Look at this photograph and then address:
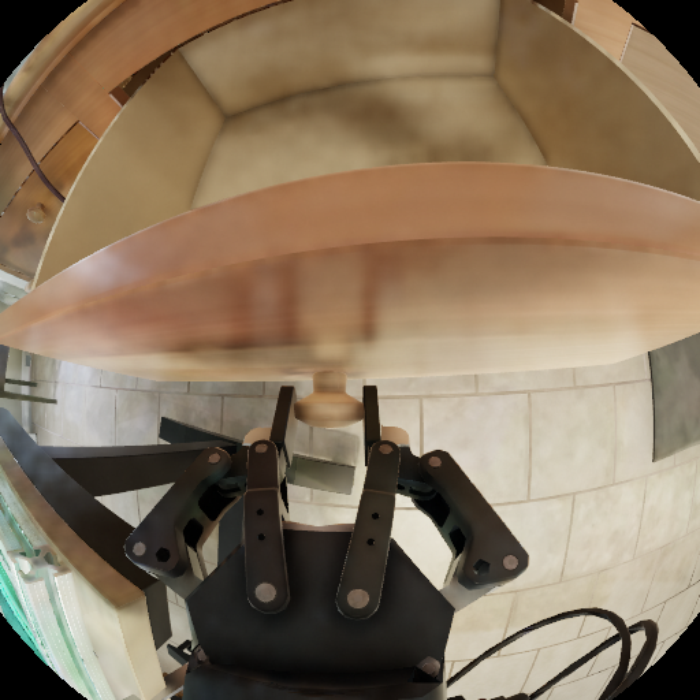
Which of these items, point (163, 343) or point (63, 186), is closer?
point (163, 343)

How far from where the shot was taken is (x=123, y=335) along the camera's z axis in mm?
91

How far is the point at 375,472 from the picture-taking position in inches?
3.99

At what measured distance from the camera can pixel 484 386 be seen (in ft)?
2.48

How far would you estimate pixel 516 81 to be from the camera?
194mm

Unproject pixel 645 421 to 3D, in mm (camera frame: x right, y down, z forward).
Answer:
(940, 228, 607)

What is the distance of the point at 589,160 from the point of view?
13.7cm

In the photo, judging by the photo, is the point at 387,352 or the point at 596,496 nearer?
the point at 387,352

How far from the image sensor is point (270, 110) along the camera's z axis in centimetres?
29.2

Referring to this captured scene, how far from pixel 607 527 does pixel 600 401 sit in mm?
413

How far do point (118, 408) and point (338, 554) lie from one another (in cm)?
138.7

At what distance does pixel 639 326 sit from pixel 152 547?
0.19 metres

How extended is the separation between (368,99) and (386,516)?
383mm

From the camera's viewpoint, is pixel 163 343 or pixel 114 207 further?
pixel 114 207

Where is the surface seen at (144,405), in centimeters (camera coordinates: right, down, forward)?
(-81.3, 21.9, 98.6)

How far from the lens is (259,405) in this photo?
881 millimetres

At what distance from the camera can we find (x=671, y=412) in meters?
0.57
